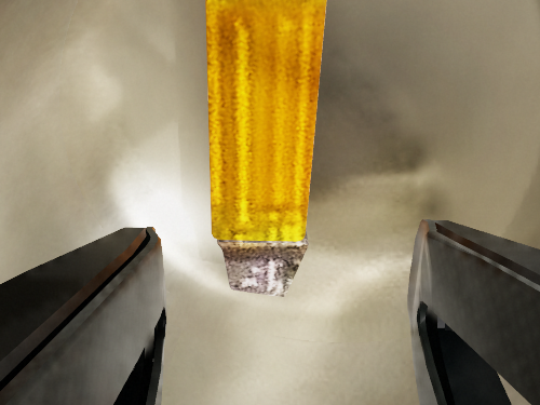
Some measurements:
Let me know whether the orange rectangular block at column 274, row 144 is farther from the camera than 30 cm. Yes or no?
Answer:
no
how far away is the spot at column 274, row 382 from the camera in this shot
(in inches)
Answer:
about 7 in
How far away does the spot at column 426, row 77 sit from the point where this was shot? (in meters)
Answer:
about 0.14 m
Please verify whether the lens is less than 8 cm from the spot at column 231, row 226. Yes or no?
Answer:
no
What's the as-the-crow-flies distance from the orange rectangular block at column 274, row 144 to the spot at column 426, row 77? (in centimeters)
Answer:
about 4 cm
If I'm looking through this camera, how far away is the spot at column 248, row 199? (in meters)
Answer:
about 0.15 m
